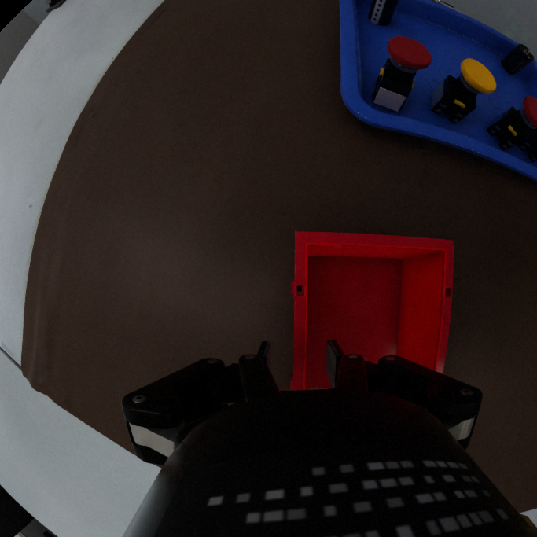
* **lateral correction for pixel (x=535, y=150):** right
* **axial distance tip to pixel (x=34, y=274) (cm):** 6.8
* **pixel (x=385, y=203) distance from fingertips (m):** 0.161
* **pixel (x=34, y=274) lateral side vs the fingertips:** left
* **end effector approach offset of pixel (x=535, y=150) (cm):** 4.2
